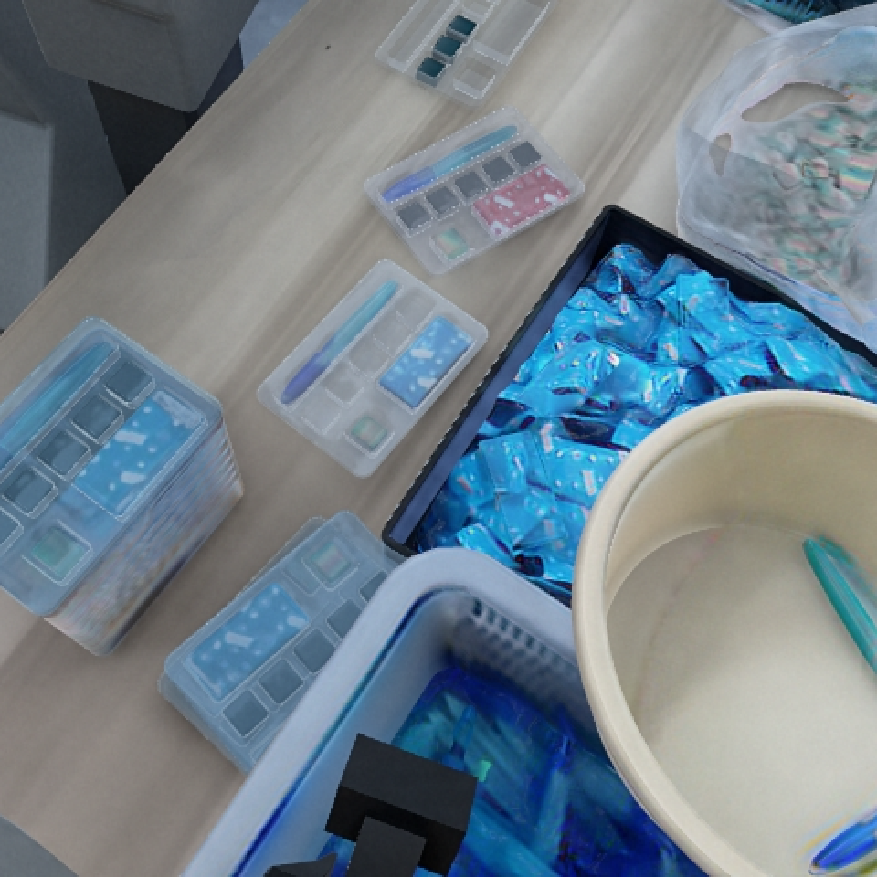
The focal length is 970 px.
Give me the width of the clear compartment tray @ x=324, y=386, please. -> 10.5 centimeters
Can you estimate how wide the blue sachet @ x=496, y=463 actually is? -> 3.5 centimeters
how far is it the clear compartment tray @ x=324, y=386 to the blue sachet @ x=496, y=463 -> 16.6 centimeters
